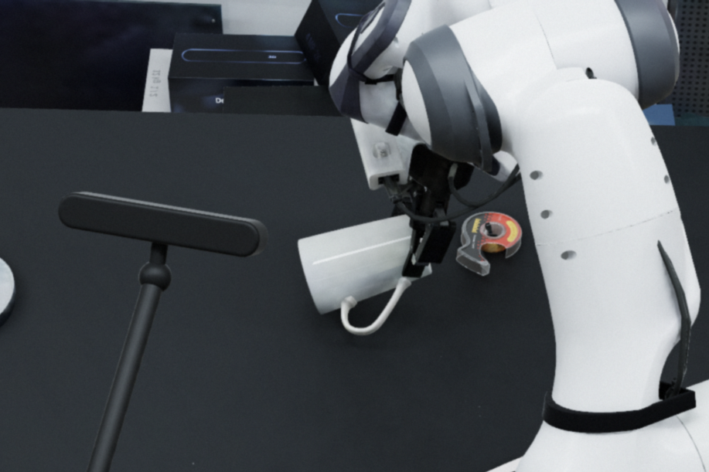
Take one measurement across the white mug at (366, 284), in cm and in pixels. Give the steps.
Real span ≈ 11.4 cm
Edge pixels: (352, 226), (377, 329)
Span in the image = √((377 − 352)² + (329 − 226)²) = 106 px
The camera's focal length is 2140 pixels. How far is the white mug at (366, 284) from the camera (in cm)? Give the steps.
Distance from the camera = focal length × real span ÷ span in the image = 2140 × 11.4 ÷ 106 = 230.2 cm
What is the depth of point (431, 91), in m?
1.617
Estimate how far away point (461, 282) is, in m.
2.383
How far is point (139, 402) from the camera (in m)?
2.248
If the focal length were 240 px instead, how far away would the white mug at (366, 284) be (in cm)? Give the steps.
Distance from the camera = focal length × real span ÷ span in the image = 240 × 11.4 ÷ 106 = 25.8 cm
